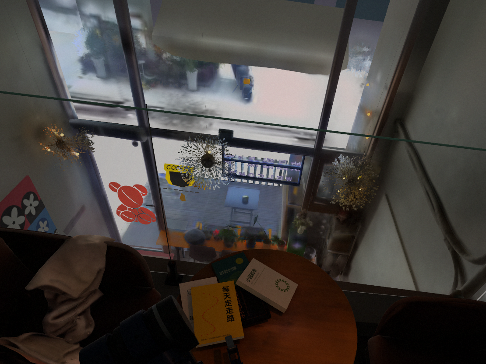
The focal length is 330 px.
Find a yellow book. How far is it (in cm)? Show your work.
Location: (209, 303)
Edge pixels: (193, 317), (239, 309)
Span in pixels = sqrt((239 - 193)**2 + (317 - 309)**2) = 47 px
True span ~ 16.3 cm
Distance = focal length * true span / span in pixels = 330 * 16.3 / 47 = 114.4 cm
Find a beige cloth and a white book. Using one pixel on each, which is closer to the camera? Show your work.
Beige cloth: at (67, 313), depth ~ 142.0 cm
White book: at (279, 292), depth ~ 127.4 cm
Compare the depths: 127.4 < 142.0
Answer: white book
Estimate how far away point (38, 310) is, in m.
1.51
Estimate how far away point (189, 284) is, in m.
1.30
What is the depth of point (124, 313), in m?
1.55
